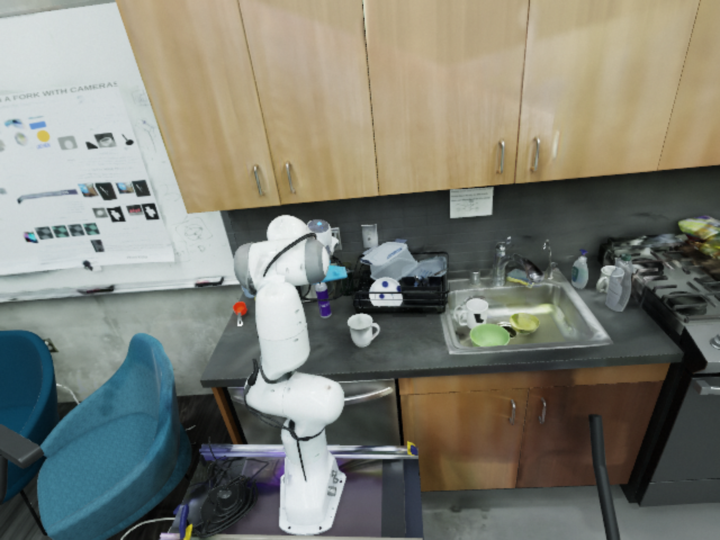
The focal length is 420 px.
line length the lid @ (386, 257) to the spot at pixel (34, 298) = 6 feet
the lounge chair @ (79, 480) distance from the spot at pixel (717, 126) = 9 feet
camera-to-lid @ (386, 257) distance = 6 feet
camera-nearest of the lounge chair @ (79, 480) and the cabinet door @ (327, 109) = the cabinet door
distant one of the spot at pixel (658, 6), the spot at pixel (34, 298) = the spot at pixel (34, 298)
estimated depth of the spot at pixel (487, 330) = 5 feet
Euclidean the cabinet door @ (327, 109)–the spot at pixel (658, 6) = 3 feet
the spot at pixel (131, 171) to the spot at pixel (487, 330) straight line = 5 feet
